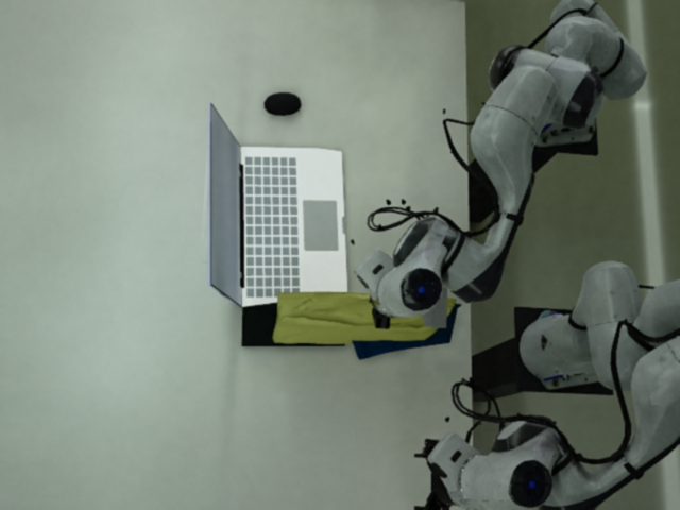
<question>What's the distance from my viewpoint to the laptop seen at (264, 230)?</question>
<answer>186 cm</answer>
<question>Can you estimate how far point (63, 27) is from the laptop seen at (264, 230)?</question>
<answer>70 cm</answer>
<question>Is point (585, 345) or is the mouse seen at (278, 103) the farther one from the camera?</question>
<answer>the mouse seen at (278, 103)</answer>
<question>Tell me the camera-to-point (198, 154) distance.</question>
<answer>190 cm</answer>
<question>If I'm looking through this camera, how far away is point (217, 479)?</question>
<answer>172 cm</answer>
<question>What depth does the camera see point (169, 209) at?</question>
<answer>185 cm</answer>
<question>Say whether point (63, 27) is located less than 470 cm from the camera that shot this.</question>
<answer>yes</answer>
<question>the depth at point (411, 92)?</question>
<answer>203 cm</answer>
